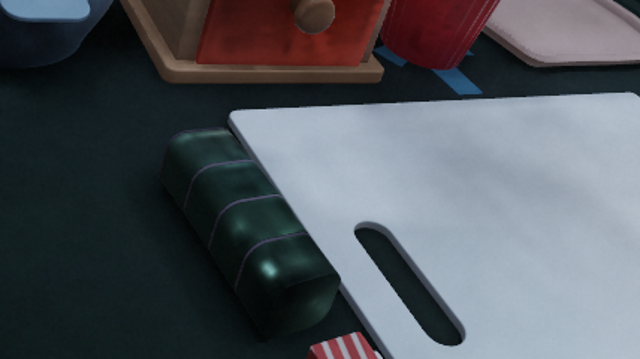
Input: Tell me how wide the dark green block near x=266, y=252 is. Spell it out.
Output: Four centimetres
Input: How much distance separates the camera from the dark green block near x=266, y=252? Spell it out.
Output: Thirty-five centimetres
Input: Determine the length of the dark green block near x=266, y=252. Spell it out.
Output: Eleven centimetres
